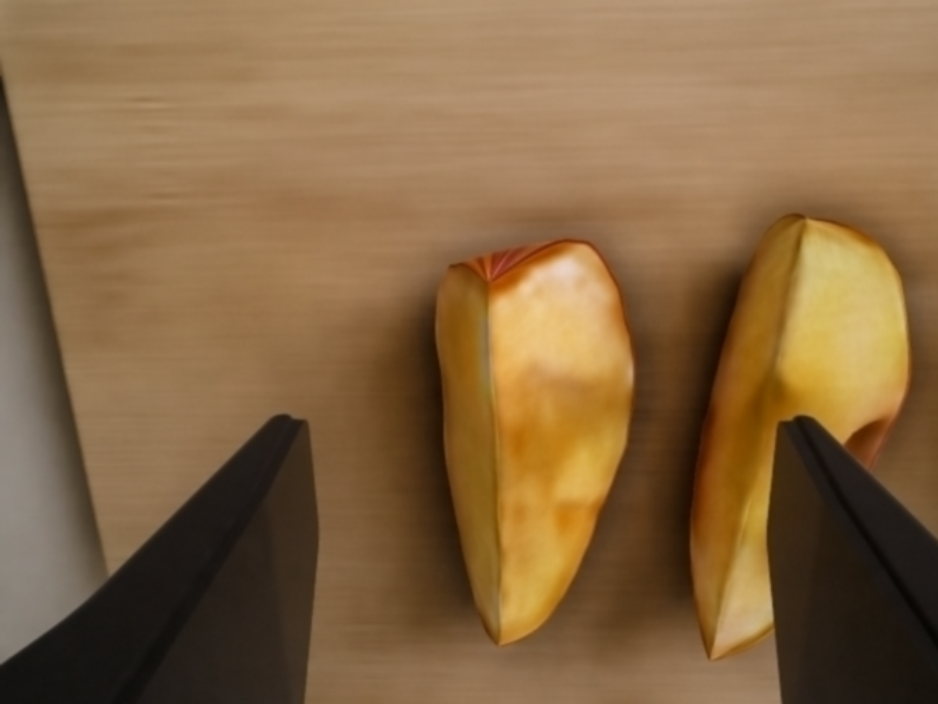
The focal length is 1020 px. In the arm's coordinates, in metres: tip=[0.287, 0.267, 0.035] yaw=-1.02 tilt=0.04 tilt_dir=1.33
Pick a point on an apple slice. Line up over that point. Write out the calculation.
Apple slice: pixel (556, 433)
Where the gripper would land: (551, 317)
Gap right in the picture: about 0.001 m
Gap up in the picture: about -0.017 m
Picture right, in the arm's axes = (cos(yaw), sin(yaw)) = (cos(-1.02), sin(-1.02)) = (0.523, -0.852)
Picture up, in the arm's axes = (-sin(yaw), cos(yaw)) = (0.852, 0.523)
Move = gap right * picture right + gap up * picture up = 0.001 * (0.523, -0.852) + (-0.017) * (0.852, 0.523) = (-0.014, -0.010) m
Target = tip + move = (0.287, 0.267) + (-0.014, -0.010) = (0.273, 0.257) m
Length of the move = sqrt((-0.014)^2 + (-0.010)^2) = 0.017 m
Lined up before the move (within 0.02 m)? 0.017 < 0.02, so yes
